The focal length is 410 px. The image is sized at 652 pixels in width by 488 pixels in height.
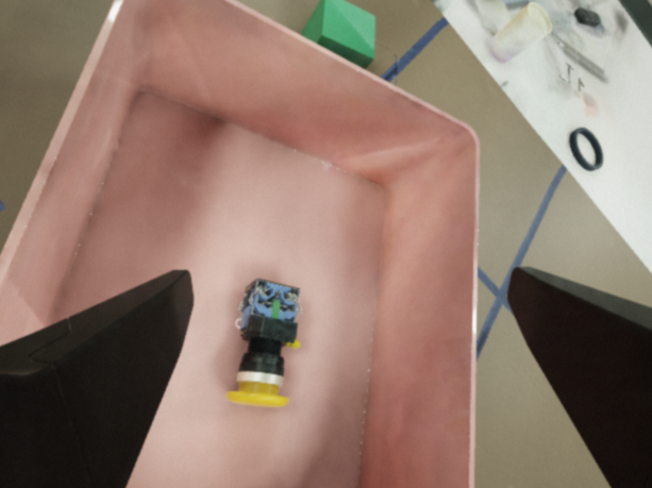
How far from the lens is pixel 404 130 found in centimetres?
30.9

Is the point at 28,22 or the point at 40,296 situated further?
the point at 28,22

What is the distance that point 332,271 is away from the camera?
1.088 feet

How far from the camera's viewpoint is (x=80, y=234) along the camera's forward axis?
0.832 ft

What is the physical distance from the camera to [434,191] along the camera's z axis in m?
0.324

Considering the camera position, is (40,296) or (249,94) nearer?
(40,296)

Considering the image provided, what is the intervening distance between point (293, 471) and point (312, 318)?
10.3 cm

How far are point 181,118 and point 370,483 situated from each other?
293mm

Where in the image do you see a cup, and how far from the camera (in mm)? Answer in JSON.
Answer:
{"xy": [504, 48], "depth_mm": 658}

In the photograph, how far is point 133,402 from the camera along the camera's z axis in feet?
0.265

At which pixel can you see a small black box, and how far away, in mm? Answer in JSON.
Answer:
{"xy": [586, 17], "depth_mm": 851}

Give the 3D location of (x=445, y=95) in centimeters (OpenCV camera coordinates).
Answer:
(13.3, -16.6, 46.4)

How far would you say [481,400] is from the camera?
375 mm

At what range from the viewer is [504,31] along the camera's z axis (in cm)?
65.0

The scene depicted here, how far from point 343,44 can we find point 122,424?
1.091 ft

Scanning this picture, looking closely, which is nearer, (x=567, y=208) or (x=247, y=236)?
(x=247, y=236)

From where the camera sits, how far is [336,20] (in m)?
0.344

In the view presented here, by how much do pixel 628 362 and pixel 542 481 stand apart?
395 millimetres

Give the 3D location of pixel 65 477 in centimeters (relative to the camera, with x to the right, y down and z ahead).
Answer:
(-4.0, 3.5, 6.3)
